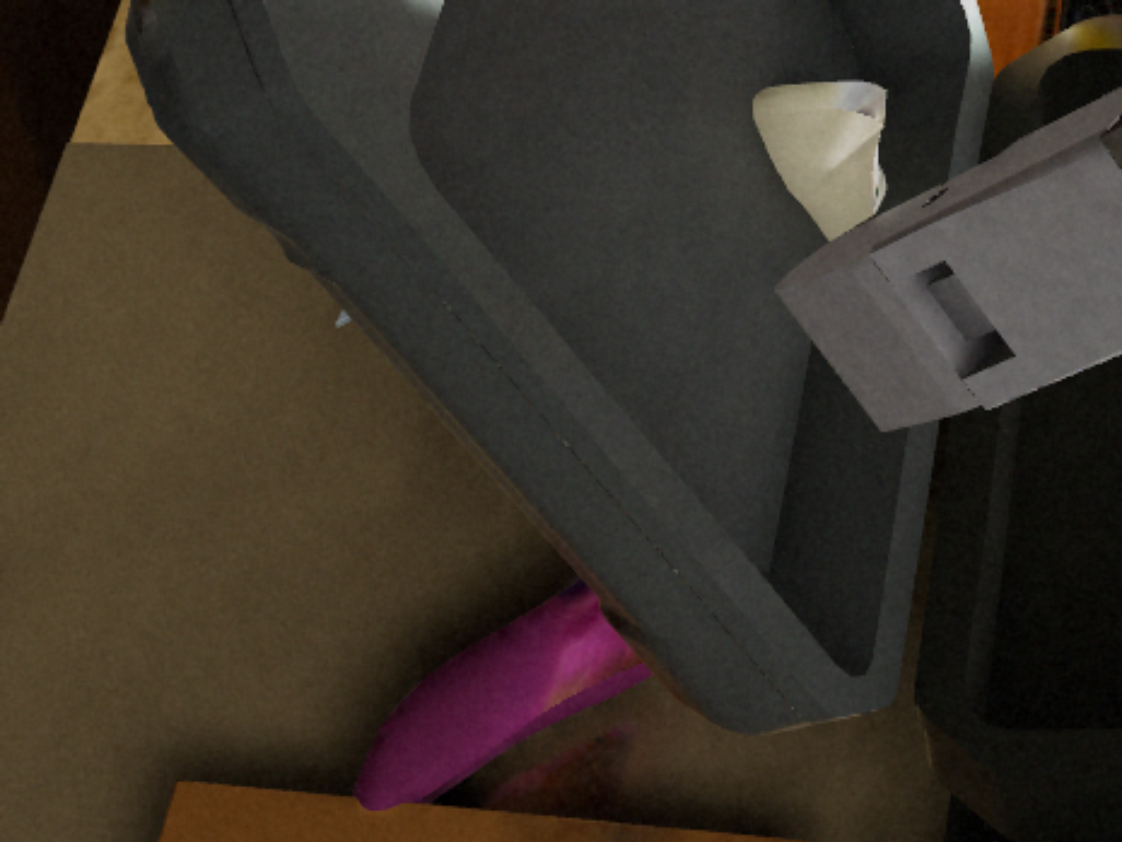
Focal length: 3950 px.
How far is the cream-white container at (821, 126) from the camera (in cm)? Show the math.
True size ≈ 2.9 cm
Edge pixels: (772, 161), (877, 161)
Size in pixels = 877 − 772 = 105 px
Depth = focal length × true size / size in pixels = 3950 × 2.9 / 105 = 109.1 cm
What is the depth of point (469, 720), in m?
1.011
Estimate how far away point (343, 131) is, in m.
0.792
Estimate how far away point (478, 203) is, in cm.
89.9
